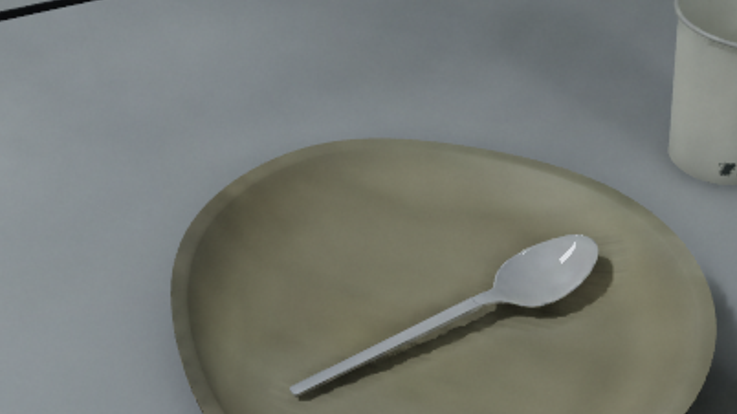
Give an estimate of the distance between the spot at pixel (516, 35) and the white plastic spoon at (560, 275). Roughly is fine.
24 cm
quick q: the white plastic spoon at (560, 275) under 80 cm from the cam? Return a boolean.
True
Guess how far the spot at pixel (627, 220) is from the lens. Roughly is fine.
61 cm
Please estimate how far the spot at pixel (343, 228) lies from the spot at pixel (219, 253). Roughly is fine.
7 cm
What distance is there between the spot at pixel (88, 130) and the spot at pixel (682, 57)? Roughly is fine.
32 cm
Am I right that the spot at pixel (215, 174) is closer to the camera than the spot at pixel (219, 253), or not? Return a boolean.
False
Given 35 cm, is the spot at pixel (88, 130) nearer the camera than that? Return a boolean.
False
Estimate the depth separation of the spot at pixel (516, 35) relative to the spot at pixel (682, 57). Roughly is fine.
15 cm
